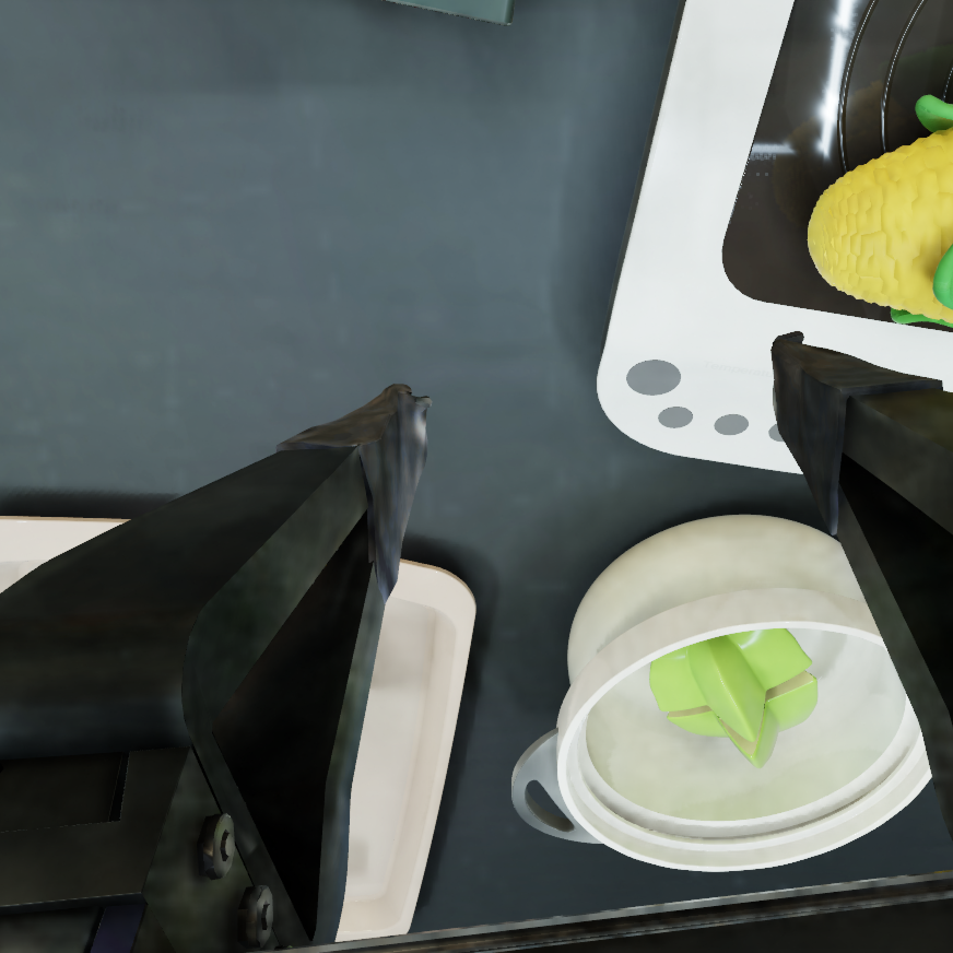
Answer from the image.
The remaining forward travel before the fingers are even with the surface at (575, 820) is 35 mm.
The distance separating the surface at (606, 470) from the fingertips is 130 mm.
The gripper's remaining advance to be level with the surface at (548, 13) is 97 mm.
